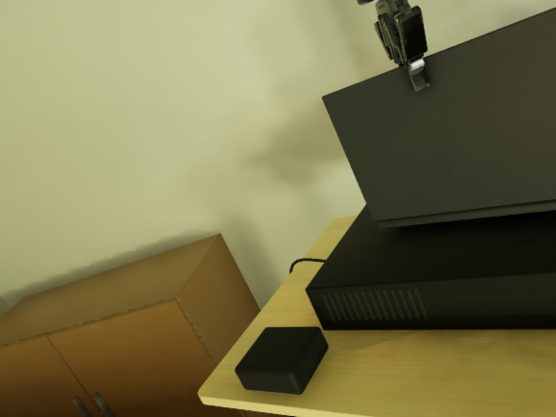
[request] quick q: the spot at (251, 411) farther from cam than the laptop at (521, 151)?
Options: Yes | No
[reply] Yes
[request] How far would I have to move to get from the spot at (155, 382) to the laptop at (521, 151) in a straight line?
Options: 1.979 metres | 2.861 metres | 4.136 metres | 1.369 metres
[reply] 1.369 metres
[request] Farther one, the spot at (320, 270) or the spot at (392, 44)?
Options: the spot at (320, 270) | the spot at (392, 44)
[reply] the spot at (320, 270)
